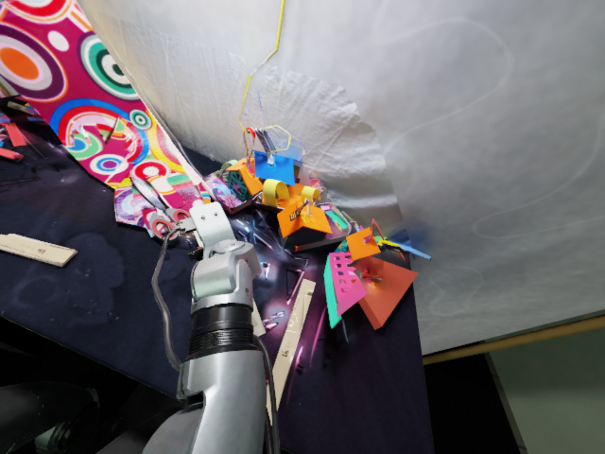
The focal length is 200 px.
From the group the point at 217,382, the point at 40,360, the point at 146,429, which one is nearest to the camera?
the point at 217,382

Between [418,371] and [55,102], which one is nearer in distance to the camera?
[418,371]

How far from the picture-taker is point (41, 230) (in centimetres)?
39.6

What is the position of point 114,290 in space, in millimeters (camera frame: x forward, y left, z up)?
(365, 336, -114)

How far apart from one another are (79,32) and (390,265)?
3.005ft

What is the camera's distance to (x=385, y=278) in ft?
1.66

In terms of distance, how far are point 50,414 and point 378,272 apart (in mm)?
755

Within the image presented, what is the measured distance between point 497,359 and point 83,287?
198.1 centimetres

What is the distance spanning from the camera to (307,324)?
1.363ft

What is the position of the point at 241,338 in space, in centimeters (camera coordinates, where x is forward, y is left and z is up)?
(17.9, 5.3, -9.7)

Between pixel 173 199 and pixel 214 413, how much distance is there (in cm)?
49.3

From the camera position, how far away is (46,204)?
431 millimetres

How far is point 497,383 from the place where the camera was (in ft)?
3.97

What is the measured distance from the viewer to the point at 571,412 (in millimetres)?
934

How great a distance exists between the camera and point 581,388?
0.93 meters

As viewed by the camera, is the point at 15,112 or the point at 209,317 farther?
the point at 15,112

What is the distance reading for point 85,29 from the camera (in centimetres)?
46.2
